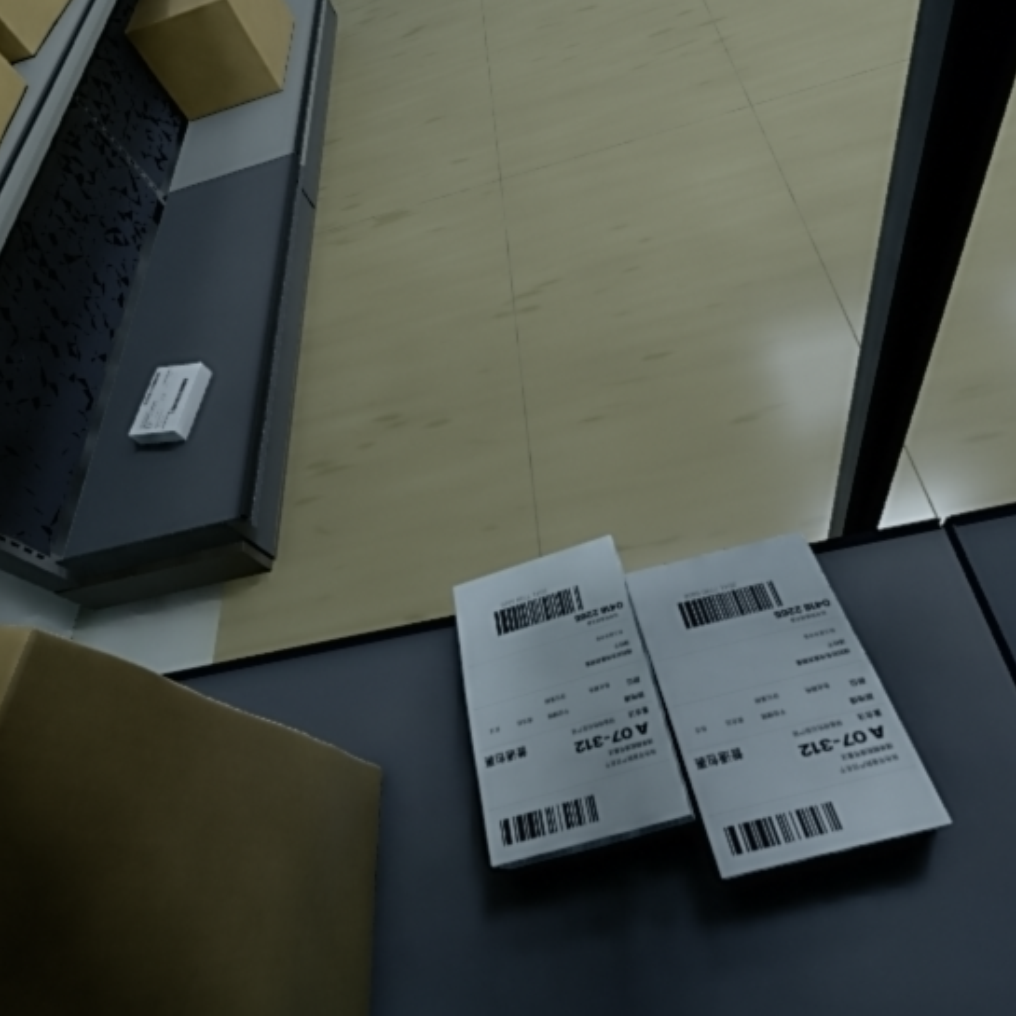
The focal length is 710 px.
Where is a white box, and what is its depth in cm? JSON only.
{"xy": [604, 783], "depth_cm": 36.1}
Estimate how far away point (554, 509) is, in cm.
122.4
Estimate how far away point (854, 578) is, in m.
0.415
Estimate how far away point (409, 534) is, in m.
1.273
